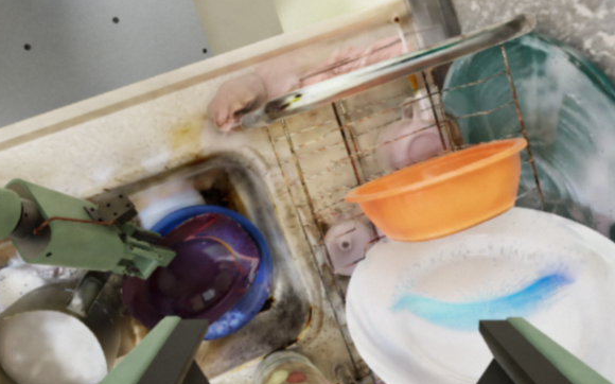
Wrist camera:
Q1. What's the distance to the orange container seen at (418, 199) from the camera position? In cm, please. Digits only.
A1. 36.3

Q2. Of the metal dish rack seen at (268, 111) and the printed utensil cup seen at (295, 370), which has the smaller depth?
A2. metal dish rack

Q3. Distance of the spot at (383, 154) from the lens? In cm, please. Digits only.
A3. 61.1

Q4. Please identify which of the spot at (354, 205) and the spot at (100, 98) is nearest the camera.
A4. spot at (100, 98)

Q5. Estimate depth: the spot at (369, 55). In cm, please. Digits only.
A5. 61.5

Q6. Give me the range from the camera to the spot at (220, 121). In cm, please. Digits only.
A6. 58.2

Q7. Can you tell how far the spot at (47, 304) is from the camera? In cm, please. Digits only.
A7. 58.7

